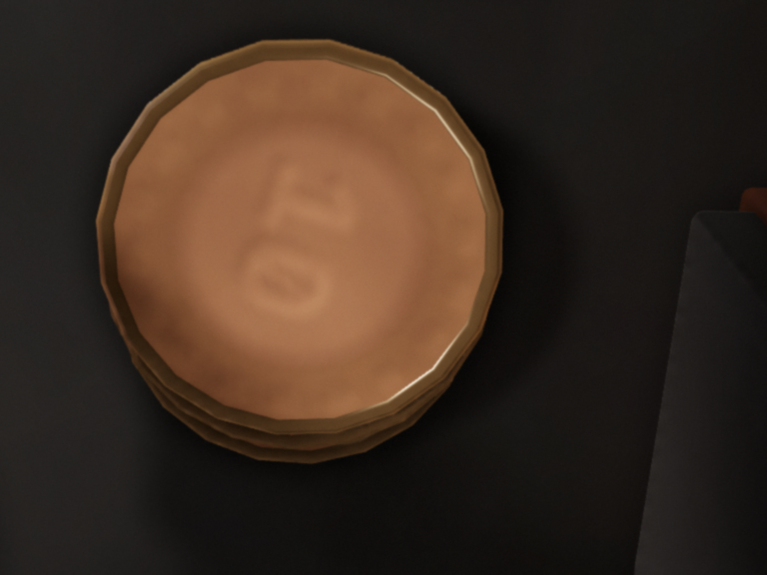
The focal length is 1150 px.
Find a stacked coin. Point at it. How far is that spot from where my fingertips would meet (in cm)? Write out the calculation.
Where the fingertips would meet: at (311, 404), depth ≈ 6.6 cm
Stacked coin: at (309, 257), depth ≈ 7.5 cm
Forward = object depth − fingertip depth = 7.5 − 6.6 = 0.9 cm
Right of the fingertips ≈ 0.0 cm
Down from the fingertips ≈ -0.9 cm
Straight-line distance = √(forward² + right² + down²) = √(0.9² + 0.0² + (-0.9)²) = 1.3 cm
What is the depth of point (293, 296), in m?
0.08
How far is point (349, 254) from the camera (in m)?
0.07
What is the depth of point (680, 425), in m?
0.06
